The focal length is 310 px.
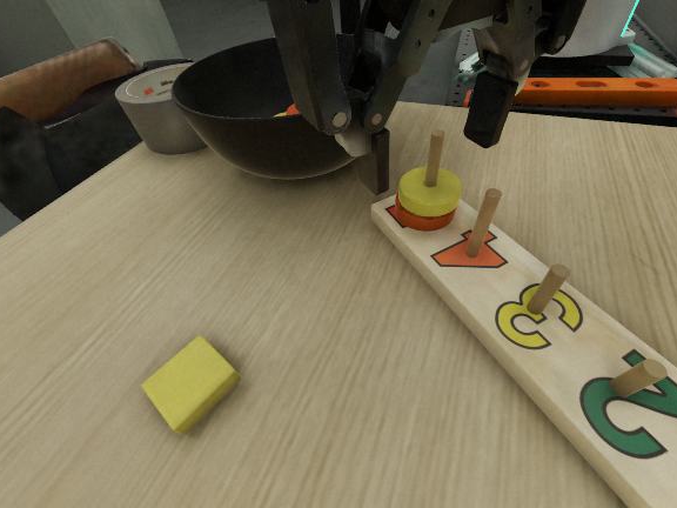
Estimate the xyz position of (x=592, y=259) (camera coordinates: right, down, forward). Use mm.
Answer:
(147, 3, 175)

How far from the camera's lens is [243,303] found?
0.178 meters

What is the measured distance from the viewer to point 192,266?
20.1 cm

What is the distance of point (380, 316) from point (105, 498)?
0.136m

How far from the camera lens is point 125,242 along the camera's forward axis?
0.222 meters

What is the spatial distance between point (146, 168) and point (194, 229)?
11.1 cm

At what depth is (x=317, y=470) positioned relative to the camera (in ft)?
0.403

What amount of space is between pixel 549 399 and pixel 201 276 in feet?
0.619

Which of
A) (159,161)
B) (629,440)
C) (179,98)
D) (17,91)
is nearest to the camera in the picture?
(629,440)

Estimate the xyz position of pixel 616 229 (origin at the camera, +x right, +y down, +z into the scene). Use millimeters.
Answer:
(173, -15, 187)

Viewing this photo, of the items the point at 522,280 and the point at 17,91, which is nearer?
the point at 522,280

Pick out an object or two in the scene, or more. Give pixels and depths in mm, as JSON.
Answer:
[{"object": "wooden board", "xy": [525, 314], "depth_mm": 144}, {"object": "yellow ring", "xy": [433, 204], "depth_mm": 169}, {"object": "spirit level", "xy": [551, 89], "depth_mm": 367}, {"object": "orange-red ring", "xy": [411, 222], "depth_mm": 182}]

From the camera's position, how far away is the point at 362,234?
20.5 cm

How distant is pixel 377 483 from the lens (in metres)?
0.118

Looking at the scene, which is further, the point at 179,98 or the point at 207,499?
the point at 179,98

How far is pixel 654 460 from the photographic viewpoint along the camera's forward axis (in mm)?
104

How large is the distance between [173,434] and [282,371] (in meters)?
0.052

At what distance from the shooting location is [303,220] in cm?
22.0
